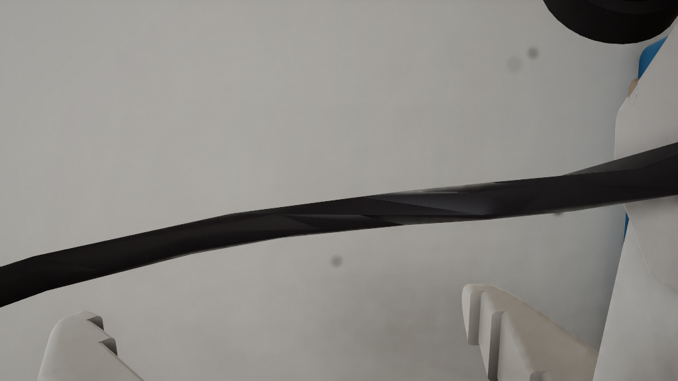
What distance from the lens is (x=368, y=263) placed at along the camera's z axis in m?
0.23

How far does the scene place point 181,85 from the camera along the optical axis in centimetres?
21.7

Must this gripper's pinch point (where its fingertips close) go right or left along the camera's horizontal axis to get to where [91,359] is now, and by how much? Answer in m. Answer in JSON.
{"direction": "left", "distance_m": 0.046}

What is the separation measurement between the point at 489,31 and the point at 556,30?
22 mm

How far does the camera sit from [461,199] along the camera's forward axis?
0.06 meters

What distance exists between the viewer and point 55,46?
21.1 centimetres

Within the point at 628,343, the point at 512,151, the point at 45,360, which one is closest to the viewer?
the point at 628,343

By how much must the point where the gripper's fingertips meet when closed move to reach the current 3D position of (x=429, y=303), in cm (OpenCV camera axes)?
(2.0, 1.5, 8.5)

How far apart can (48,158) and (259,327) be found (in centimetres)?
7.8

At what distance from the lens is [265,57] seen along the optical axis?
221 mm

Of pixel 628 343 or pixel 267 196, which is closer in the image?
pixel 628 343

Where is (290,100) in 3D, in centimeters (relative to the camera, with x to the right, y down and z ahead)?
(-1.4, -2.7, 22.3)

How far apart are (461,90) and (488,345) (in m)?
0.12

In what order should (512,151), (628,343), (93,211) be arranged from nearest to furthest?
1. (628,343)
2. (93,211)
3. (512,151)

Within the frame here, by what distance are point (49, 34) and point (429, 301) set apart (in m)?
0.14

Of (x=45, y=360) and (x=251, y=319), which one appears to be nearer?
(x=45, y=360)

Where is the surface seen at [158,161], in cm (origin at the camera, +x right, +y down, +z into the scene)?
(-5.2, -0.8, 21.8)

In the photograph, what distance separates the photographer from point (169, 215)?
0.22 metres

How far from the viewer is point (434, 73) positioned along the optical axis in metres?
0.23

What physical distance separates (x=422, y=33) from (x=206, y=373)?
0.399ft

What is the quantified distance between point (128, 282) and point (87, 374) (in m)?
0.11

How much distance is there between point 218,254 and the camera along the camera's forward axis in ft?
0.73

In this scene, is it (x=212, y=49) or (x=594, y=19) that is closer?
(x=594, y=19)

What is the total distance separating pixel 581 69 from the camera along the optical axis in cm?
23.8

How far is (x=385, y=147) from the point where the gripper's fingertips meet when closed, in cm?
8.7

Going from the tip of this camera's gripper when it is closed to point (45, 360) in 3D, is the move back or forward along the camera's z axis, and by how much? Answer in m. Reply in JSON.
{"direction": "back", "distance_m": 0.032}

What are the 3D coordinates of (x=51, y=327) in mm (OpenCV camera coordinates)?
(-83, 40, 216)
